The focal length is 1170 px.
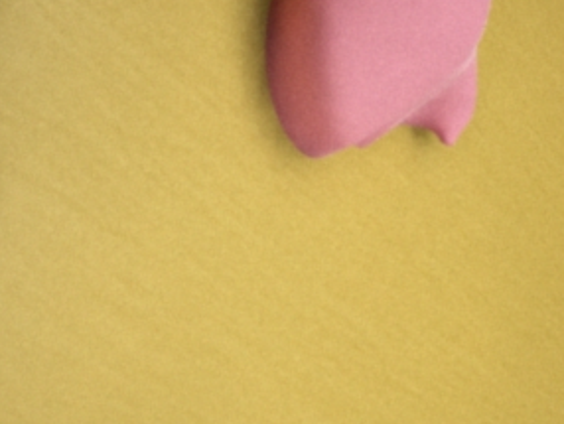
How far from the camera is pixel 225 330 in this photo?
0.459 m

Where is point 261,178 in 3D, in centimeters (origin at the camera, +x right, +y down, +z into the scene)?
(-0.8, -1.3, 45.7)

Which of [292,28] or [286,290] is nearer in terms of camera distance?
[292,28]

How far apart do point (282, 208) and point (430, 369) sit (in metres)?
0.147

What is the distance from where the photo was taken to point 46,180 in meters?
0.384

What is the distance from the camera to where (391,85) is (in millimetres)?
427

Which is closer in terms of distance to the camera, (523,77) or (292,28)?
(292,28)

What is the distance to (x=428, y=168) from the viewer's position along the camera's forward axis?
535 millimetres

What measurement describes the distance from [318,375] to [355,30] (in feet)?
0.546

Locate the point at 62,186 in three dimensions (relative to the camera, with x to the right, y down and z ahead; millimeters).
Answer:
(-73, -8, 389)

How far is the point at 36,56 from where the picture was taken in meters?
0.373

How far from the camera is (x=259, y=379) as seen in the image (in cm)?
48.0

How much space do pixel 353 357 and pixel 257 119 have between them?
13.2 cm

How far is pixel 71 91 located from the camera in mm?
385

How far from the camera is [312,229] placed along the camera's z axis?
48.5 centimetres

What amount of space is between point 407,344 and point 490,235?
75 millimetres

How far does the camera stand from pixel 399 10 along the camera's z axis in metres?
0.408

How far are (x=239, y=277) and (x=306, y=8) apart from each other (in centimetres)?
11.0

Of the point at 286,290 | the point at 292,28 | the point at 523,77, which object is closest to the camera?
the point at 292,28

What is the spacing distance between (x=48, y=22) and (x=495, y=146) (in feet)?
0.880

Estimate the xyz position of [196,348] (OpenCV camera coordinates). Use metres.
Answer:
(-0.033, 0.053, 0.450)

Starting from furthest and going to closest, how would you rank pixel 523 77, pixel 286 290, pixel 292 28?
1. pixel 523 77
2. pixel 286 290
3. pixel 292 28
